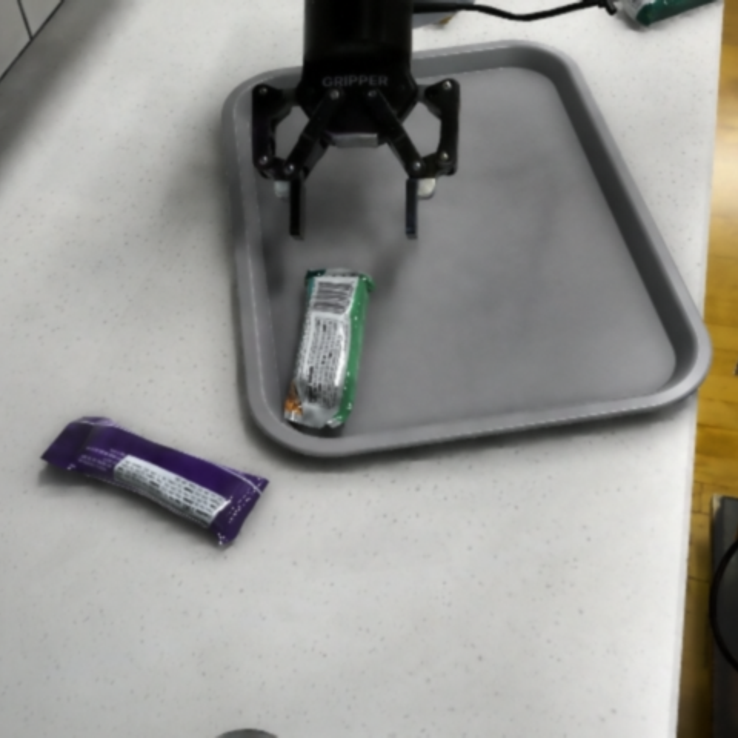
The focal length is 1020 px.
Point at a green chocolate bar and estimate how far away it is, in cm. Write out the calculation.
Location: (326, 351)
Edge pixels: (299, 342), (361, 354)
Size in pixels = √((361 − 299)² + (354 − 342)²) = 63 px
Actual size ≈ 4.1 cm
Distance from the camera = focal length × actual size / size in pixels = 1020 × 4.1 / 63 = 66.4 cm
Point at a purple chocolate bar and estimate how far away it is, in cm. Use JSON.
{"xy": [200, 485], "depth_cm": 61.4}
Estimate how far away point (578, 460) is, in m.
0.64
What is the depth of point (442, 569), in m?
0.59
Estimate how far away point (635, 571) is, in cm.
58.4
